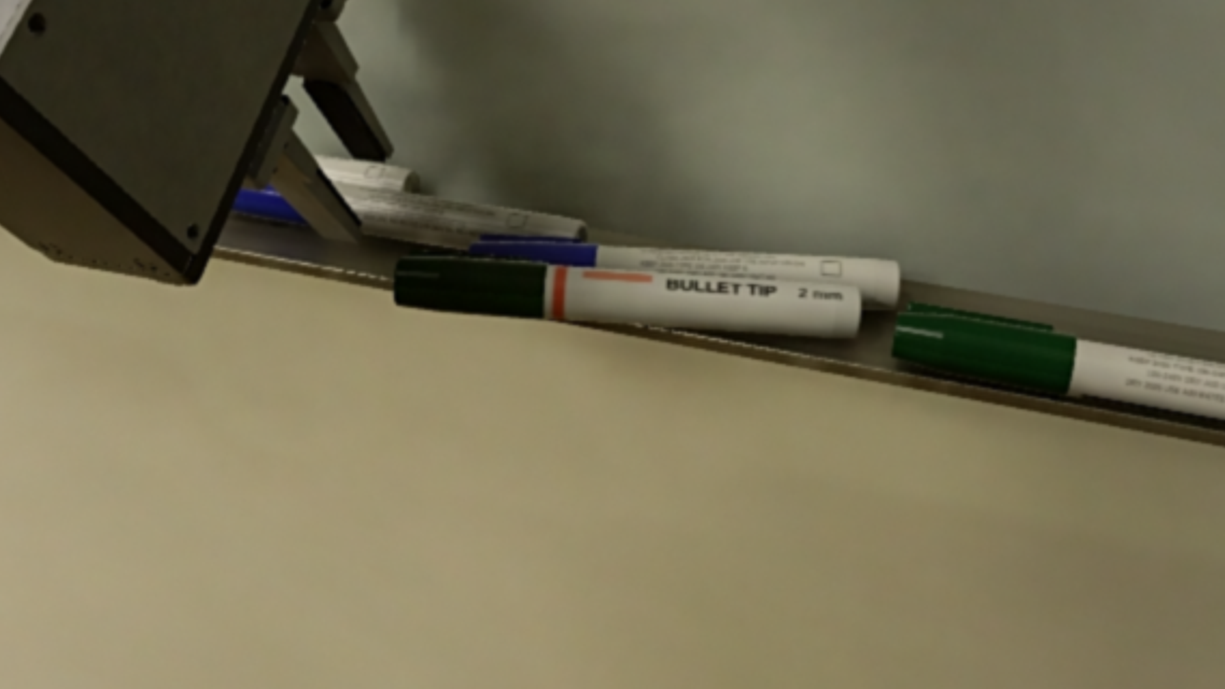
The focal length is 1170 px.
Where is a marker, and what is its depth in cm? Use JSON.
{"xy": [819, 317], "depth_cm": 35.2}
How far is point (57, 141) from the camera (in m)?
0.23
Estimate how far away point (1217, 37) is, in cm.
32.2
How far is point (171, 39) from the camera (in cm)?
26.2
